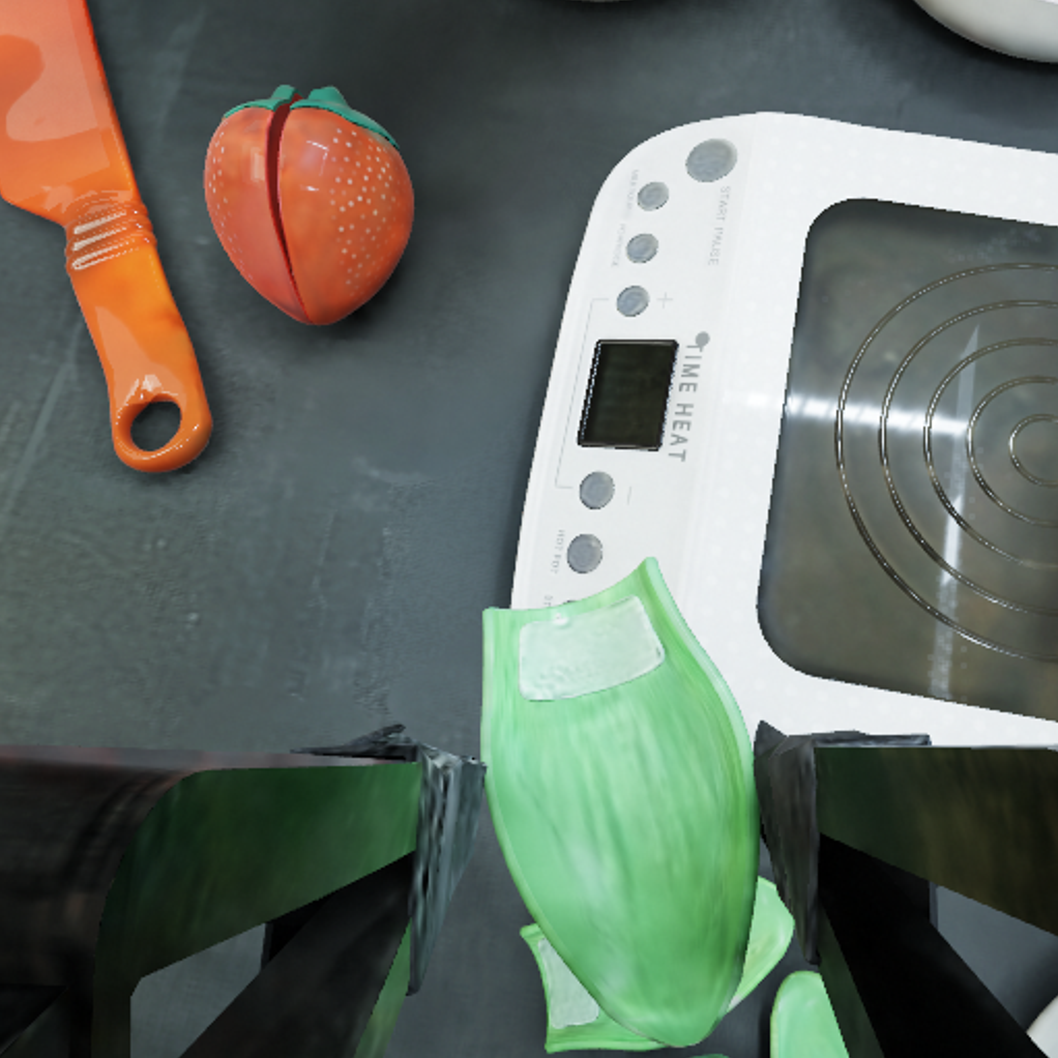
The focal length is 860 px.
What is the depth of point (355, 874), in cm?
6.8
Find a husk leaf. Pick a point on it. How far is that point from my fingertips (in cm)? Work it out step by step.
Where the fingertips would meet: pixel (619, 769), depth: about 11.7 cm
Husk leaf: pixel (667, 918), depth: about 10.7 cm
Forward = object depth - fingertip depth = 10.7 - 11.7 = -1.0 cm
Right of the fingertips: about 0.6 cm
Down from the fingertips: about 1.6 cm
Distance = sqrt(forward^2 + right^2 + down^2) = sqrt((-1.0)^2 + 0.6^2 + 1.6^2) = 2.0 cm
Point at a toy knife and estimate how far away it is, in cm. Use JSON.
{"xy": [69, 121], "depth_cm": 24.8}
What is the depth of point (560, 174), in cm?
24.5
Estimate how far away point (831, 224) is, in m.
0.200
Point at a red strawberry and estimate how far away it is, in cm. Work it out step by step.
Position in the image: (340, 266)
Edge pixels: (281, 214), (411, 188)
Size in the image = sqrt((411 - 281)^2 + (214 - 188)^2) = 133 px
Actual size: about 3.3 cm
Distance = focal length * actual size / size in the image = 860 * 3.3 / 133 = 21.3 cm
